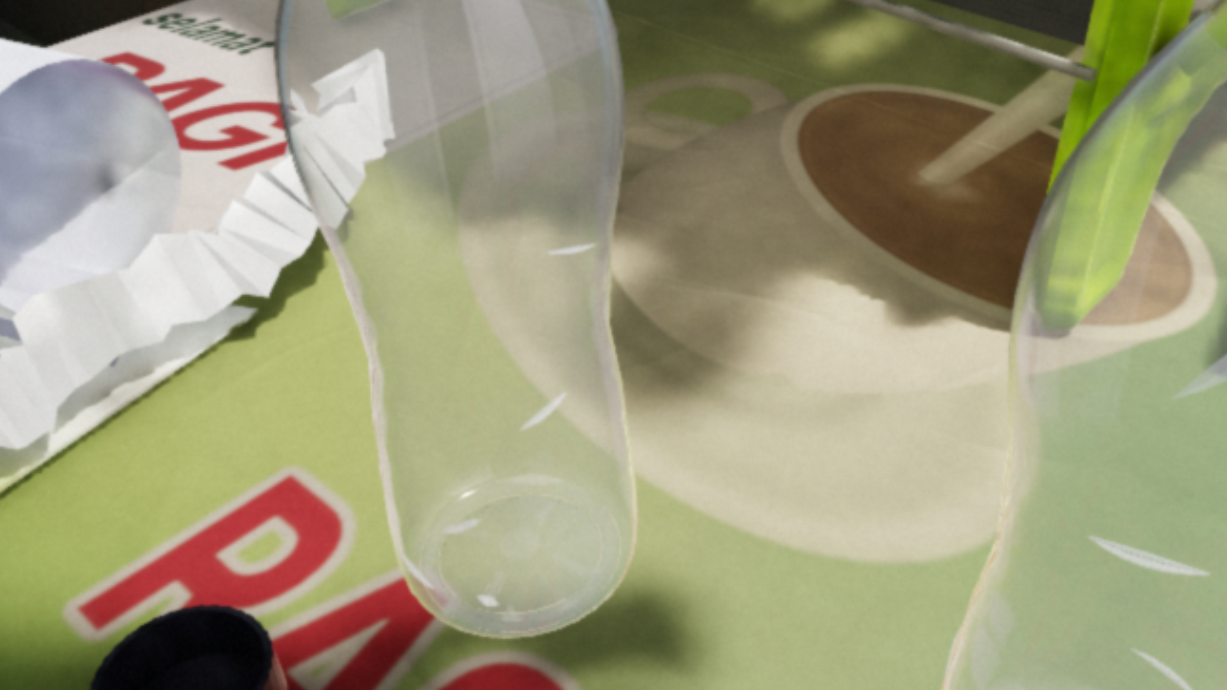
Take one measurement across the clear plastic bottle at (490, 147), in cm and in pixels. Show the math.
Actual size ≈ 6.2 cm
Opposite edges: (294, 167), (624, 134)
Size in the image = √((624 − 294)² + (167 − 134)²) = 332 px
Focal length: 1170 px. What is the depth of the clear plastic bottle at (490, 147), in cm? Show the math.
Distance from the camera = focal length × actual size ÷ size in the image = 1170 × 6.2 ÷ 332 = 21.8 cm
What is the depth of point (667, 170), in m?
0.48
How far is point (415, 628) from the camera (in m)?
0.30
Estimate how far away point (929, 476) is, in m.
0.34
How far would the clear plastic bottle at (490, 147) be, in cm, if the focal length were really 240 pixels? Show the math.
Distance from the camera = focal length × actual size ÷ size in the image = 240 × 6.2 ÷ 332 = 4.5 cm
